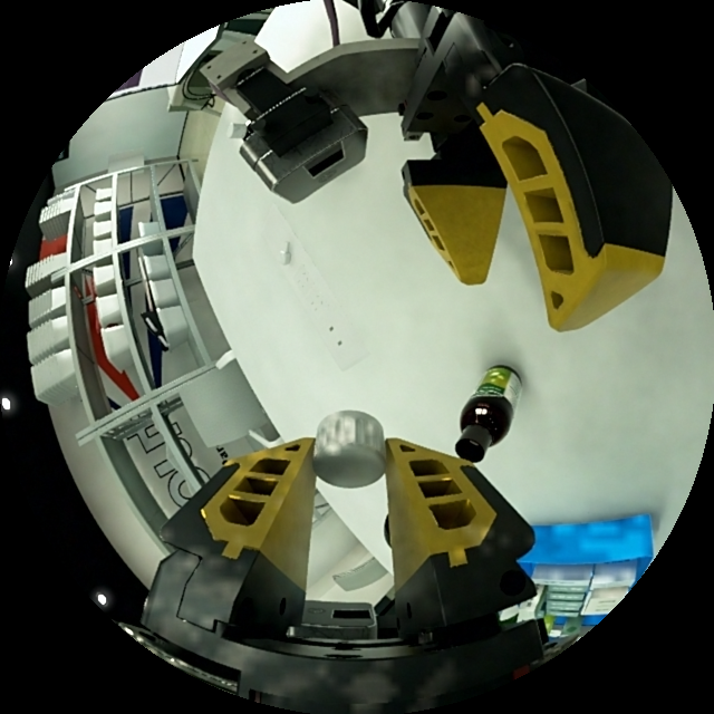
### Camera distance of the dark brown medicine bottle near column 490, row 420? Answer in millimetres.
171 millimetres

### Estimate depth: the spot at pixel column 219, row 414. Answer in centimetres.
137.6 centimetres

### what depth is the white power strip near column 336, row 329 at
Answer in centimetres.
39.3 centimetres

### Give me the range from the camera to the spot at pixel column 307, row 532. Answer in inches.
2.9 inches

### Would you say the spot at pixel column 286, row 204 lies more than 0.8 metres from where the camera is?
no

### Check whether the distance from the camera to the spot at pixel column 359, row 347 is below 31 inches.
yes

